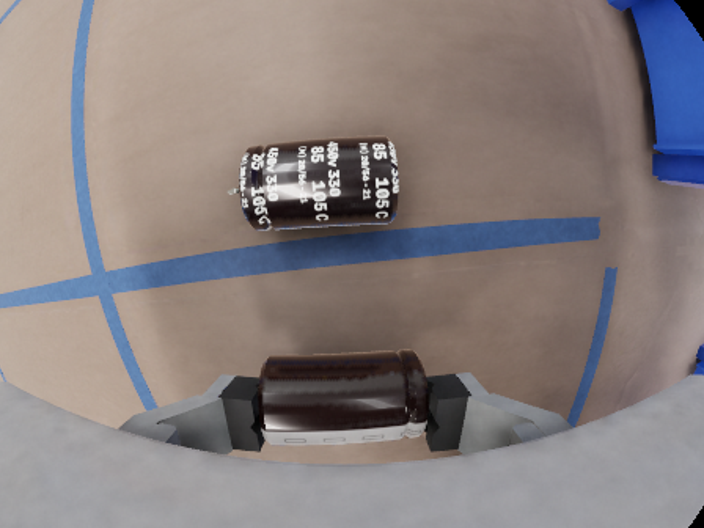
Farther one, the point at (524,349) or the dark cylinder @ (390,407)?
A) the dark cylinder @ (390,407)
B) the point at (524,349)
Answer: B)
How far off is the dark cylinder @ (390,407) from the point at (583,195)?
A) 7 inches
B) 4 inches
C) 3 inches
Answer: B)
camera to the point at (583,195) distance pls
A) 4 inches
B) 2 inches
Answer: A)
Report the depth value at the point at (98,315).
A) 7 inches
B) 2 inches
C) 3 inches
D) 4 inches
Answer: D)
